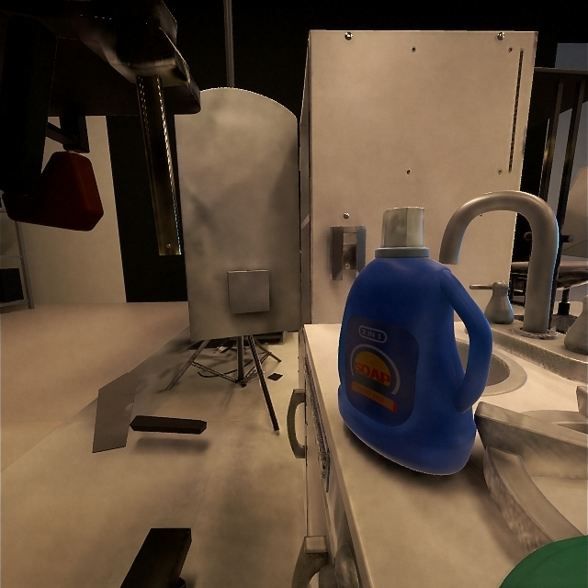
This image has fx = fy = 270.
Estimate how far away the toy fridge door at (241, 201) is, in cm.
55.7
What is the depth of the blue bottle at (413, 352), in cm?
12.5
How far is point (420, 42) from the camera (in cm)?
34.9
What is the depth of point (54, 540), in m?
0.520
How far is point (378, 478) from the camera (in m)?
0.128
